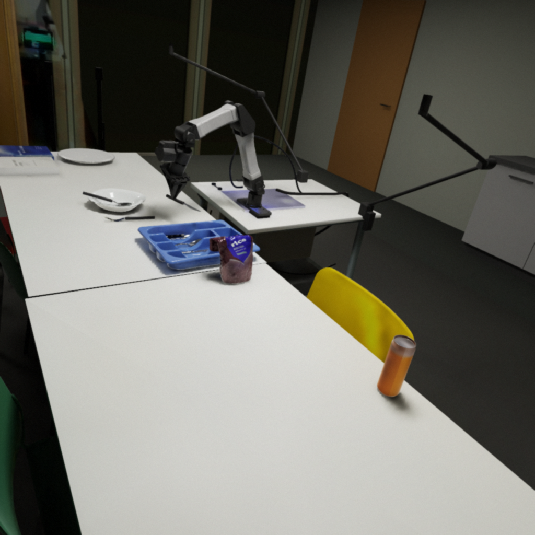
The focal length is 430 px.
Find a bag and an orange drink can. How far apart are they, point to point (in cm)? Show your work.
Bag: at (242, 246), depth ≈ 134.1 cm
Orange drink can: at (388, 378), depth ≈ 97.7 cm
Gap in the image plane ≈ 47.1 cm
Depth gap = 134.1 − 97.7 = 36.4 cm
Total distance = √(gap in the image plane² + depth gap²) = √(47.1² + 36.4²) = 59.5 cm
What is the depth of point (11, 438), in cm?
94.7
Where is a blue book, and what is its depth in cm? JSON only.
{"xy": [22, 149], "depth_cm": 218.7}
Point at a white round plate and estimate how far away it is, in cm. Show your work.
Position in the image: (101, 156)
Edges: (58, 155), (114, 155)
Span in the image = 114 − 58 = 56 px
Physical span ≈ 28.3 cm
Distance from the camera = focal length × physical span / span in the image = 430 × 28.3 / 56 = 217.3 cm
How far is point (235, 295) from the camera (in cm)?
129.8
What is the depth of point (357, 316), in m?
1.394
